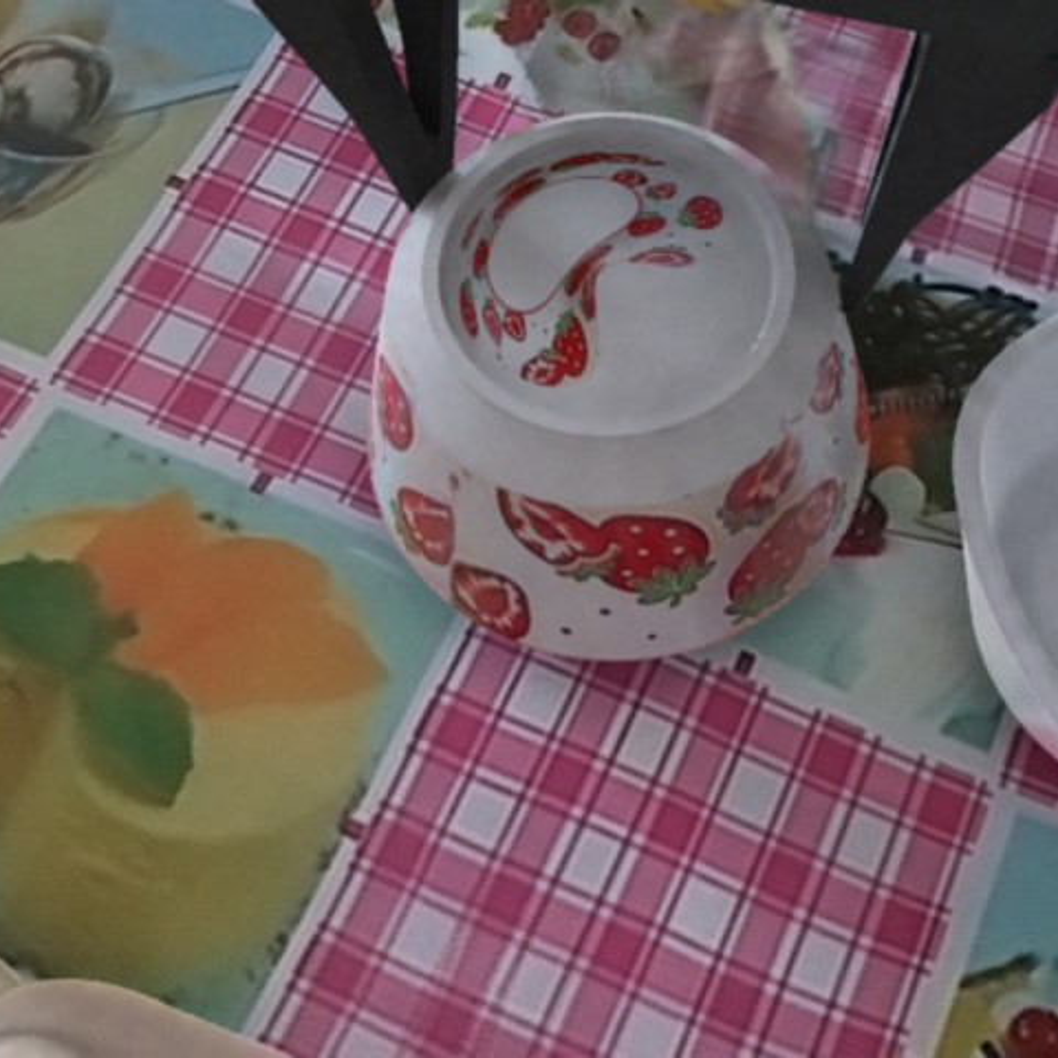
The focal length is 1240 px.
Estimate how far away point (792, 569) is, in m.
0.26
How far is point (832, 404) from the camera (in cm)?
24.0
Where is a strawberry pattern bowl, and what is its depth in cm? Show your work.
Pixel: (589, 270)
Opposite edges: (586, 658), (663, 117)
Span in pixels = √((663 − 586)² + (658 − 117)²) = 546 px
True span ≈ 10.9 cm
Depth = focal length × true span / span in pixels = 1240 × 10.9 / 546 = 24.8 cm
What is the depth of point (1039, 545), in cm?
28.5
